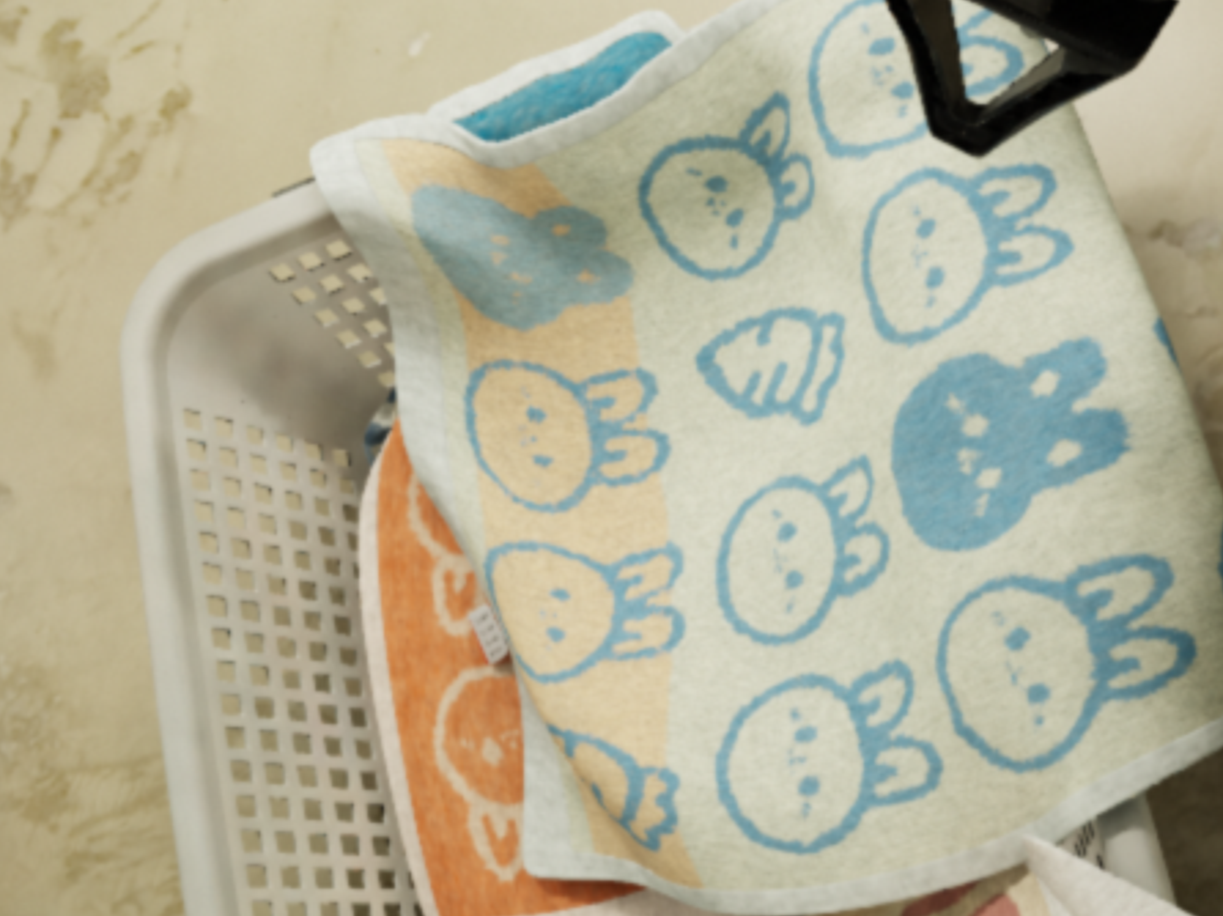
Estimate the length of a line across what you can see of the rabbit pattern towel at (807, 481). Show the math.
Physical span ≈ 26.5 cm
Opposite edges: (650, 11), (943, 889)
Span in the image = √((943 - 650)² + (889 - 11)²) = 926 px
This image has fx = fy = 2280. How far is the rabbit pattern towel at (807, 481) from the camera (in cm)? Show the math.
Depth = focal length · physical span / span in the image = 2280 · 26.5 / 926 = 65.2 cm
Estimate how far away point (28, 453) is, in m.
0.859
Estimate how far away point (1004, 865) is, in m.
0.581
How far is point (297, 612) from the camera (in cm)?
72.6
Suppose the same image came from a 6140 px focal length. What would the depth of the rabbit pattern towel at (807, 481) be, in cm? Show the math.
Depth = focal length · physical span / span in the image = 6140 · 26.5 / 926 = 175.7 cm
